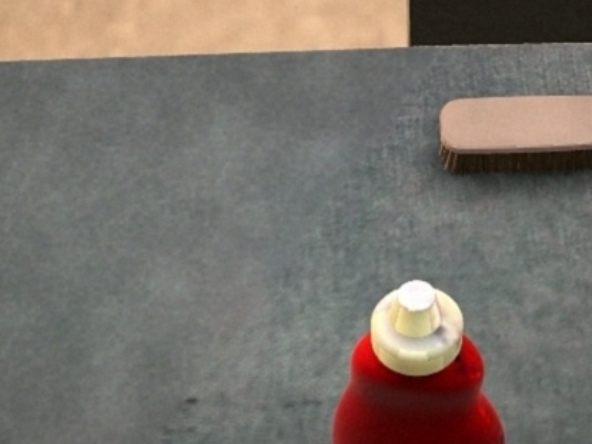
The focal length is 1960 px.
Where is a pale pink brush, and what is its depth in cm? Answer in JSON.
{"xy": [478, 127], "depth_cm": 115.3}
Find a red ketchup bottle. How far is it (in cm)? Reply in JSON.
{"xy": [401, 424], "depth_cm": 96.5}
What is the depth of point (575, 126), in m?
1.149
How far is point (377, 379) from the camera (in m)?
0.939
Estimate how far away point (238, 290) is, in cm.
113.6
